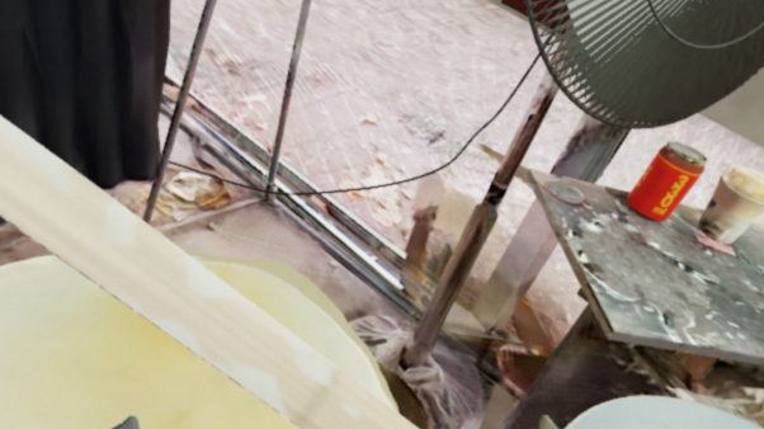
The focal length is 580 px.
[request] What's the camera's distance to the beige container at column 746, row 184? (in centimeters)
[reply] 80.8 cm
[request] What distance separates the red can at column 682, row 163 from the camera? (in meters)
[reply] 0.787 m
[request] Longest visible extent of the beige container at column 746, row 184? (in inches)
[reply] 4.4 in
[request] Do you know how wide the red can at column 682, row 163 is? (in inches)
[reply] 2.5 in
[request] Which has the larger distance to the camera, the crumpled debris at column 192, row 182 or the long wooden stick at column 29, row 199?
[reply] The crumpled debris
